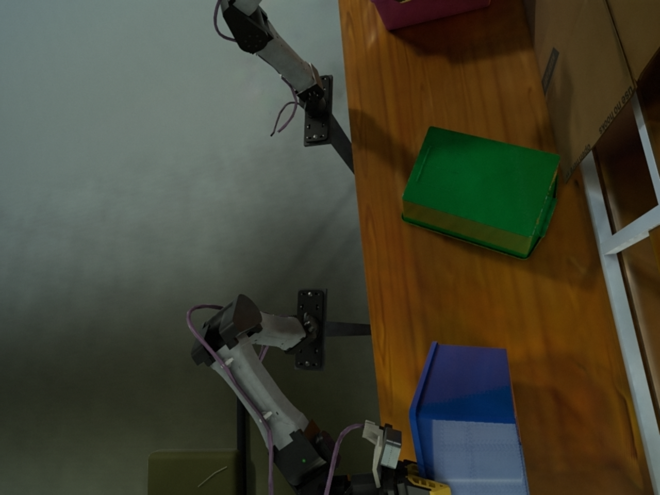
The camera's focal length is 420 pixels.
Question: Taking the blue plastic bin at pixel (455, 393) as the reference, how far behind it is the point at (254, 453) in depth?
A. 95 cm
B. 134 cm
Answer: B. 134 cm

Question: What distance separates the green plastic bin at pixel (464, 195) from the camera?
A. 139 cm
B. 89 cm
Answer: B. 89 cm

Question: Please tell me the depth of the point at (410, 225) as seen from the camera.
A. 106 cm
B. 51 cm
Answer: A. 106 cm

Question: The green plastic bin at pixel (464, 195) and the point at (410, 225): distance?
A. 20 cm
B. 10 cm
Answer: A. 20 cm

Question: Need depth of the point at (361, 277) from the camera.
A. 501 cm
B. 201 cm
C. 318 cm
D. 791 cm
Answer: B. 201 cm

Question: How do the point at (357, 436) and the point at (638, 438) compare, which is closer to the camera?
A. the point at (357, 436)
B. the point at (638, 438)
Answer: B. the point at (638, 438)

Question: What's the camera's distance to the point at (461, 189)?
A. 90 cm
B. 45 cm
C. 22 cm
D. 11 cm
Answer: A. 90 cm

